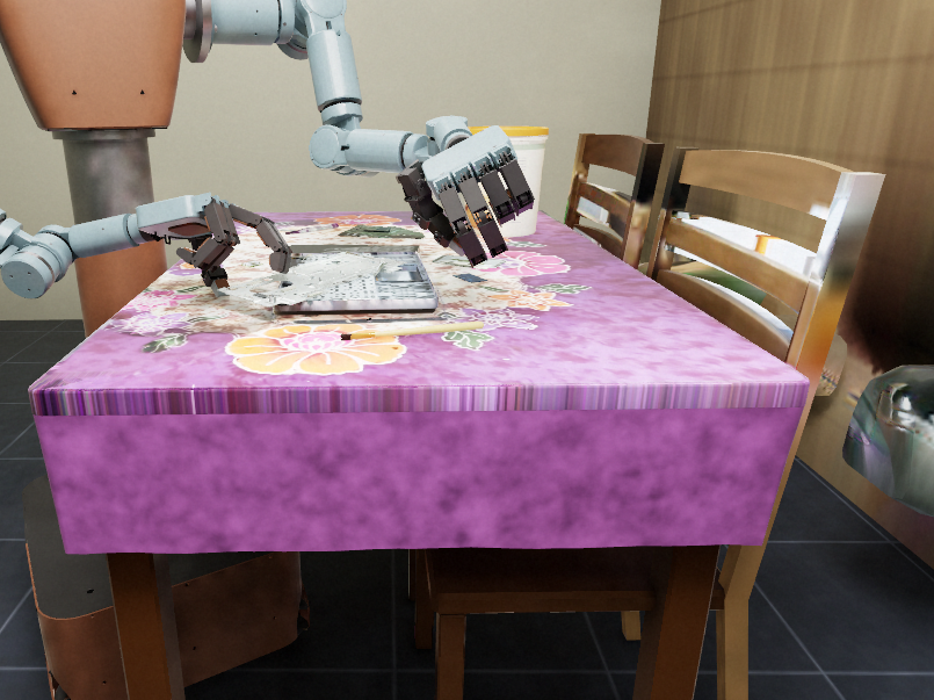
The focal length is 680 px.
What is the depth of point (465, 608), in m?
0.87
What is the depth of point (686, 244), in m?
1.09
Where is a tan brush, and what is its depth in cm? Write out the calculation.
Position in the image: (460, 325)
Endpoints: (341, 337), (483, 324)
Span in pixels = √((483 - 341)² + (337 - 324)²) = 143 px
True span ≈ 18.2 cm
Depth = focal length × true span / span in pixels = 680 × 18.2 / 143 = 86.5 cm
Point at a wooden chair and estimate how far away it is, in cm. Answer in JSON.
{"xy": [613, 153], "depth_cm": 145.1}
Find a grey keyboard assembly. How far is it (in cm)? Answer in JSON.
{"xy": [369, 296], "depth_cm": 92.4}
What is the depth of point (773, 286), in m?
0.87
